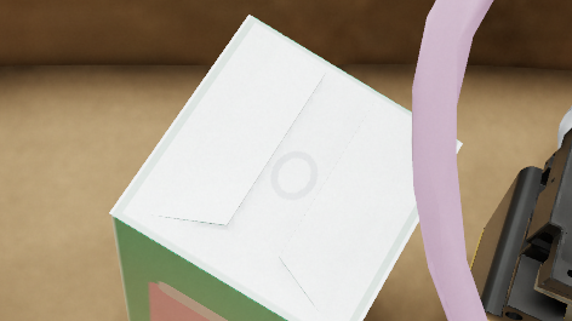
What's the camera depth reading for the spot at pixel (549, 22)? Use mm. 436mm.
Quick one: depth of the spot at pixel (278, 99)? Use mm. 249mm.
Guess how far the spot at pixel (308, 183) is from the lens. Use mm. 244mm.
between the spot at pixel (201, 170) and the spot at pixel (129, 285) which is further from camera The spot at pixel (129, 285).
Estimate depth: the spot at pixel (298, 13). Use mm. 416mm.
